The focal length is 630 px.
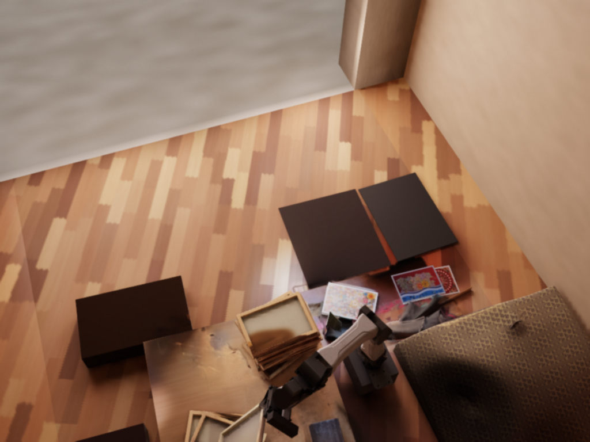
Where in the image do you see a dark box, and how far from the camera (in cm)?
(122, 332), 223.9 cm

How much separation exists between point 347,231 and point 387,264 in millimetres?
222

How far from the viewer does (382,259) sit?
2545 millimetres

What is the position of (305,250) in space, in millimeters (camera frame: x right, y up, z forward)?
(41, -121, 2558)

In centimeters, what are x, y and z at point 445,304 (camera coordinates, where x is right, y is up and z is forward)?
(58.5, -32.4, 244.2)

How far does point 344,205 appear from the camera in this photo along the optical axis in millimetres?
2691

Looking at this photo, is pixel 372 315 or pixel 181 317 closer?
pixel 372 315

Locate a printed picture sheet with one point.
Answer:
(418, 284)

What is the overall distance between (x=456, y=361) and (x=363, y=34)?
1.483 metres

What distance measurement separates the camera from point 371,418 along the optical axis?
217.7 centimetres

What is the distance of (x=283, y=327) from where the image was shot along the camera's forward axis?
2062mm

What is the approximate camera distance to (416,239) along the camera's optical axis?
259.9 centimetres

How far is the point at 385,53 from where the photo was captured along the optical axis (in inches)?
116.58

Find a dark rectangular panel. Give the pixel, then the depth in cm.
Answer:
(349, 237), 260.1 cm

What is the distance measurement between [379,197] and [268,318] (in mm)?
889

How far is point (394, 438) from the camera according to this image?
214.1cm

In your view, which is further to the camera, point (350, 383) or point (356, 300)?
point (356, 300)

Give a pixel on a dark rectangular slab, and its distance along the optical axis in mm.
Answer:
(417, 227), 2631 mm

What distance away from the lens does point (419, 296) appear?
2.454m

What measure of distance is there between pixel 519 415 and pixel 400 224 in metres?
0.882

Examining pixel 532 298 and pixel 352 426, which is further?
pixel 532 298
